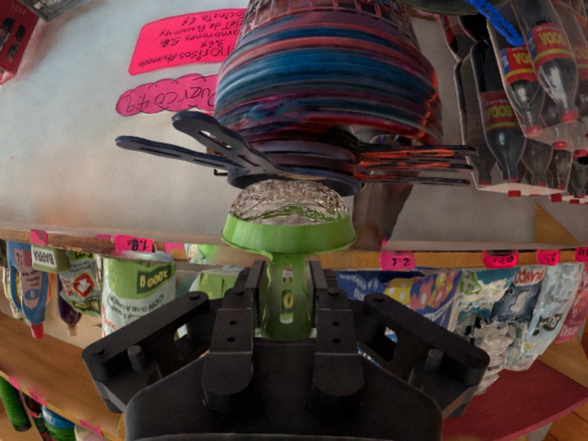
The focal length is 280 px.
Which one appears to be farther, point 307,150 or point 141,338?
point 307,150

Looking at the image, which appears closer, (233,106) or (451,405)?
(451,405)

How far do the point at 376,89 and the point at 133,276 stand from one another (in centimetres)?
35.9

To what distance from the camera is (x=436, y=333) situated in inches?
3.25

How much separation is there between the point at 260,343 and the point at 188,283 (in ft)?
1.266

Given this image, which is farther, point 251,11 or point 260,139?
point 251,11

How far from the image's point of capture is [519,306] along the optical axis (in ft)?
1.171

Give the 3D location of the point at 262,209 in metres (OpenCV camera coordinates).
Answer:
(-0.028, -0.010, 0.249)

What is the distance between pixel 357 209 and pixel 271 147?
157 millimetres

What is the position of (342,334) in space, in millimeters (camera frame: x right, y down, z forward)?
(15, 34, 79)

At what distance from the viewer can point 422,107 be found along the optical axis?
0.875ft

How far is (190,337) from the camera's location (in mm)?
107

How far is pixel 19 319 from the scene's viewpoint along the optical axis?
0.537m

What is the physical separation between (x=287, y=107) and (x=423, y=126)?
14.9 centimetres

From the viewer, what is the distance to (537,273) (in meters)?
0.343

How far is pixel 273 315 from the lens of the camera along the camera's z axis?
0.470 ft

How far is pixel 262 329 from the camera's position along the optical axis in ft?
0.416
